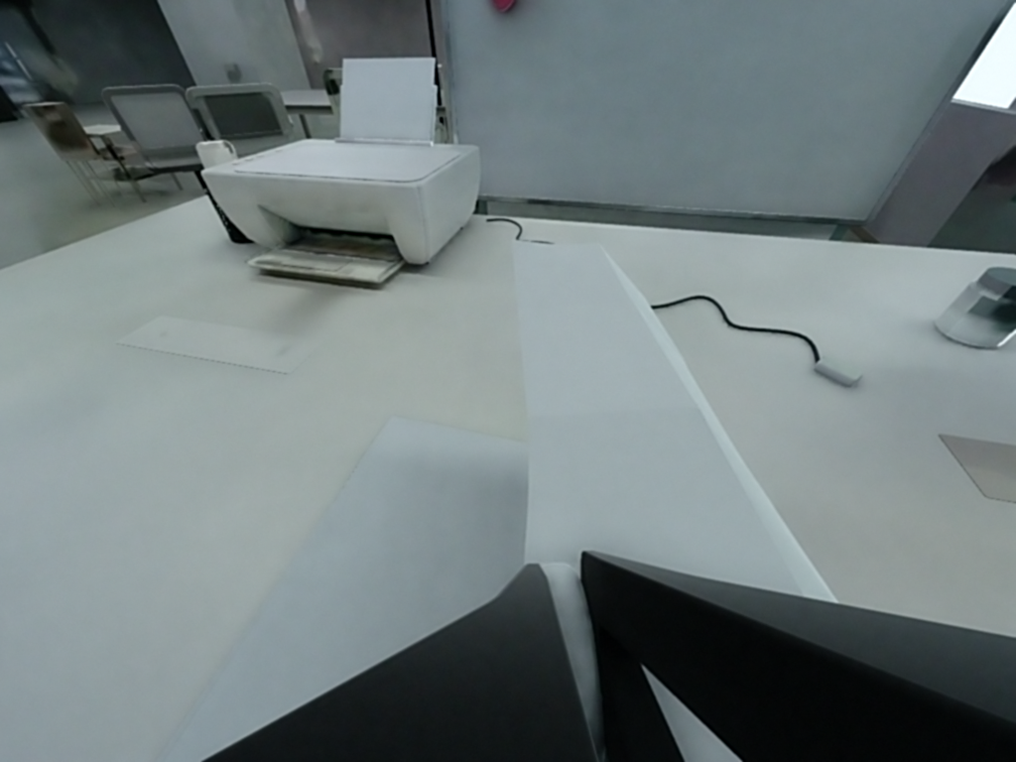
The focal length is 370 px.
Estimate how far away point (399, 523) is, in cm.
31.5
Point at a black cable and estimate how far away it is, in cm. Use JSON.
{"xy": [825, 364], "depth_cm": 44.0}
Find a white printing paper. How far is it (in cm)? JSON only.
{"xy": [160, 759], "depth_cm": 21.4}
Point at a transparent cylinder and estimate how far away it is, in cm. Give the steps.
Pixel: (994, 295)
Endpoints: (975, 281), (975, 345)
Apparent span = 345 − 281 = 64 px
Actual span ≈ 8.2 cm
Distance = focal length × actual span / apparent span = 370 × 8.2 / 64 = 47.4 cm
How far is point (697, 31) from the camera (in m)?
0.647
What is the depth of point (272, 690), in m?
0.235
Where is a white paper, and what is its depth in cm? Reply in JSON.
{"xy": [384, 94], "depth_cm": 76.6}
